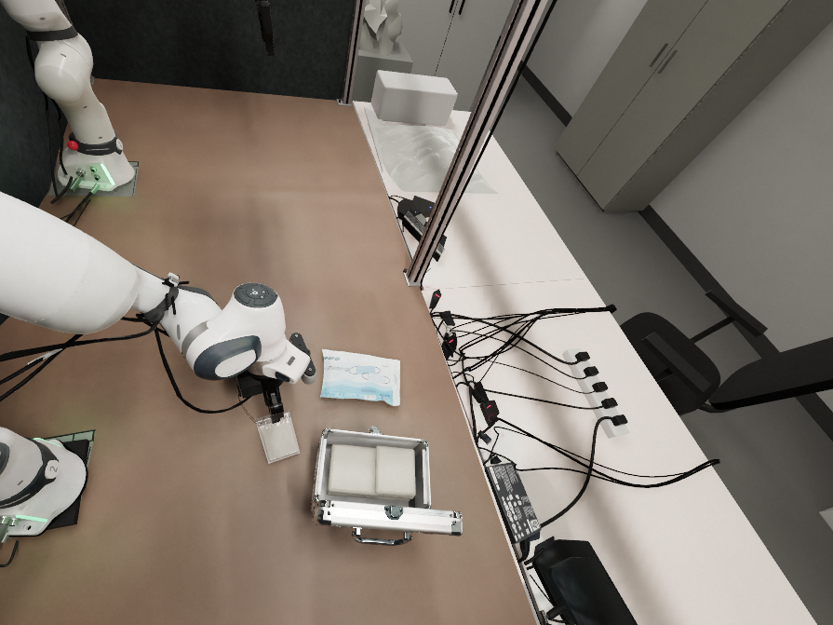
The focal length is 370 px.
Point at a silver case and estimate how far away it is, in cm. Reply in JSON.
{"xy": [393, 512], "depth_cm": 61.0}
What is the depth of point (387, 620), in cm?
77.2
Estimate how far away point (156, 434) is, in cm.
87.8
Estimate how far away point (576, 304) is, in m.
1.420
